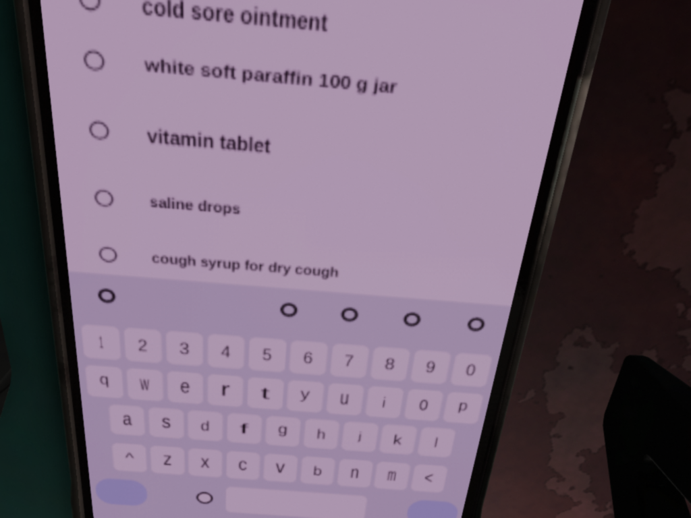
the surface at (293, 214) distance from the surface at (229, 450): 5.0 centimeters
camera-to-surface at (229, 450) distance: 14.6 centimeters
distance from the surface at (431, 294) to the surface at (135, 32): 5.8 centimeters
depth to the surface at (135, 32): 10.7 centimeters
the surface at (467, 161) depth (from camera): 11.7 centimeters
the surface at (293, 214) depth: 12.1 centimeters
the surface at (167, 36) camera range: 10.8 centimeters
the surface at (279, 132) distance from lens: 11.5 centimeters
